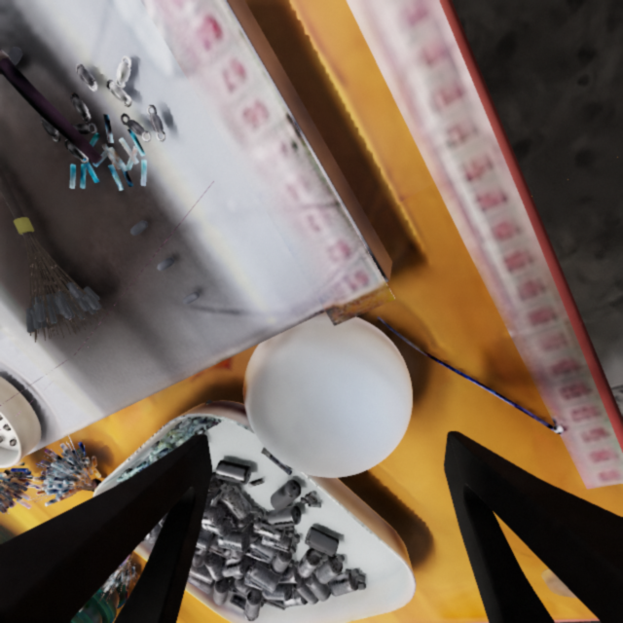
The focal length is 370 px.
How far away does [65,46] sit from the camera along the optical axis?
96mm

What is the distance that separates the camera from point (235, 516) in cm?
18.5

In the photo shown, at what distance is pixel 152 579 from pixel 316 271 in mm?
86

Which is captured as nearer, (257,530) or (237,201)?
(237,201)

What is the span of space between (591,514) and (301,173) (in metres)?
0.092

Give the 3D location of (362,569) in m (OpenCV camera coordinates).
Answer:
(0.026, 0.134, 0.192)

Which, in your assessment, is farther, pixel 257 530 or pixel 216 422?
pixel 257 530

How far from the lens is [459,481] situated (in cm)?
9.9

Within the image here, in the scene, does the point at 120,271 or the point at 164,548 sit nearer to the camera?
the point at 164,548

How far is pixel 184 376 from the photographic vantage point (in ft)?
0.456

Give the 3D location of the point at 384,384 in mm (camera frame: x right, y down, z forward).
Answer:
(22, 22, 112)

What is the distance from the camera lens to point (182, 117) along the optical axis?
0.318ft

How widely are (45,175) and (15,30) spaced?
3.7 centimetres

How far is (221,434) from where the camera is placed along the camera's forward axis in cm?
17.2

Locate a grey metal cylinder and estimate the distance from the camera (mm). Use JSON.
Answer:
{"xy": [243, 541], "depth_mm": 183}

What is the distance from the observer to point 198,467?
102 millimetres

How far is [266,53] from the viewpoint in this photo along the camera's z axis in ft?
0.306

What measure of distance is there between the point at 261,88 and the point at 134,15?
0.115ft
